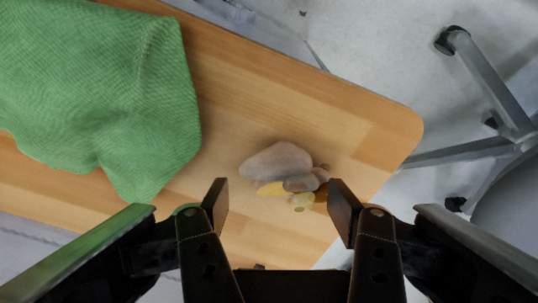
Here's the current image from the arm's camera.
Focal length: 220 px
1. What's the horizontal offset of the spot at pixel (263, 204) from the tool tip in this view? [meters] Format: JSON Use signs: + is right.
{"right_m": -0.010}
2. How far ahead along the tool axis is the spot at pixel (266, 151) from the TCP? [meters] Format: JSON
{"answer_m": 0.011}
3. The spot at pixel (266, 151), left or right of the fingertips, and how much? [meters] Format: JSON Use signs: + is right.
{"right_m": -0.008}
